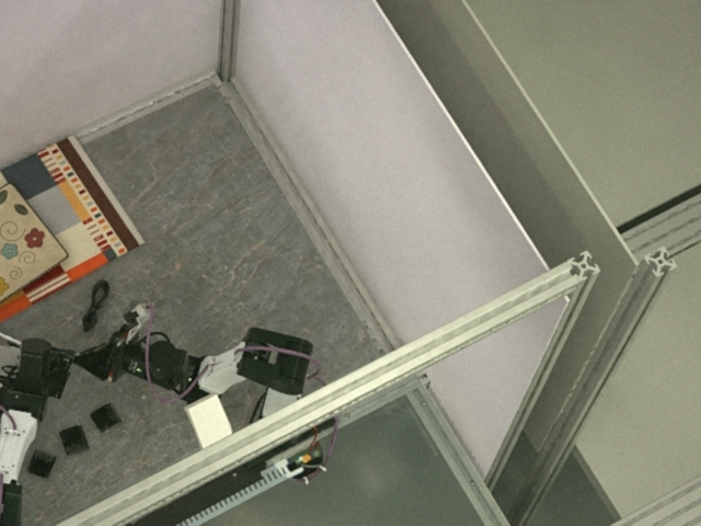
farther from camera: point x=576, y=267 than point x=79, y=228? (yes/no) no
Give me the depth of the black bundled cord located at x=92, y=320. 4.38 m
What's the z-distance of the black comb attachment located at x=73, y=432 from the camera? 4.29 m
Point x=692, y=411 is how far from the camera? 4.43 m
